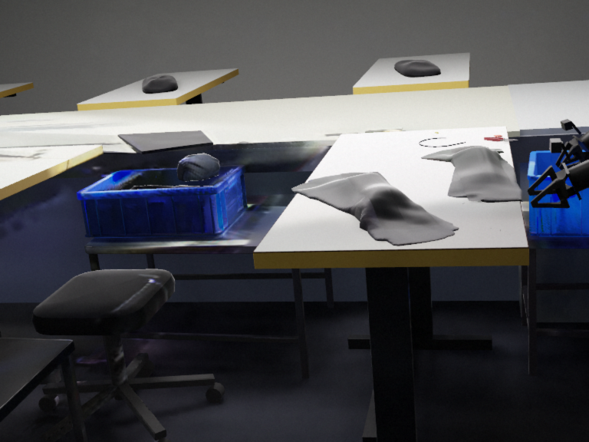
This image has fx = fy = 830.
Need depth of the black swivel stool @ (94,303) from the camera. (Unit: feet) Format: JSON

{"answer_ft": 7.8}

Report the point-to-point distance between the dark flat panel @ (144,147) and the fabric panel @ (482,183). (Unit: feet) Format: JSON

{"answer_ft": 4.8}

Guess how far the fabric panel @ (482,183) is from the lens. (Unit: feet) Format: JSON

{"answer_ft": 6.7}

What's the distance from my viewpoint to the dark cloth @ (206,163)? (Unit: feet) Format: JSON

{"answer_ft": 9.9}

Distance between point (389,241) and the dark cloth @ (206,163) please
(Unit: feet) Format: JSON

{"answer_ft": 4.6}

What's the distance to the blue crate @ (129,211) from the camera position? (Unit: feet) Format: JSON

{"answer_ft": 9.3}

what depth is point (368,266) at
(Unit: feet) Format: JSON

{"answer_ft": 5.6}

From this vantage point, how far off is point (389,241)? (Unit: feet) Format: JSON

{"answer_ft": 5.7}

